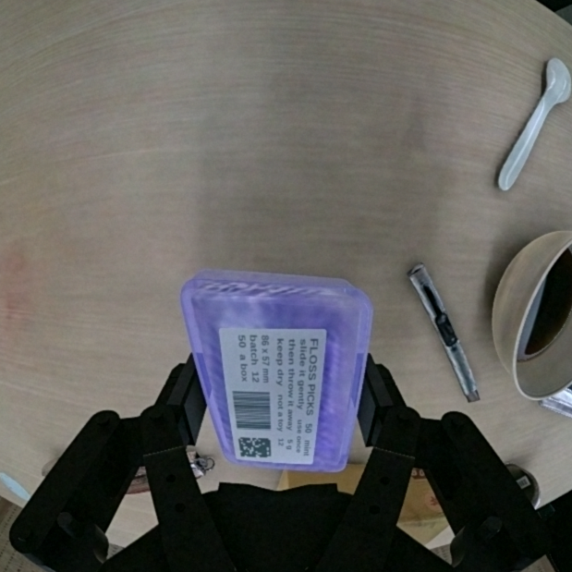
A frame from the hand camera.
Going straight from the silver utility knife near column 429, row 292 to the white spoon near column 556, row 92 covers 18.7 cm.
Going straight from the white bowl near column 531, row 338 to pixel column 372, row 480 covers 20.0 cm.
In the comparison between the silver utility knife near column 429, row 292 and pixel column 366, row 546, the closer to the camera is pixel column 366, row 546.
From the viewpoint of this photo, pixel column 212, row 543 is 4.3 cm away.
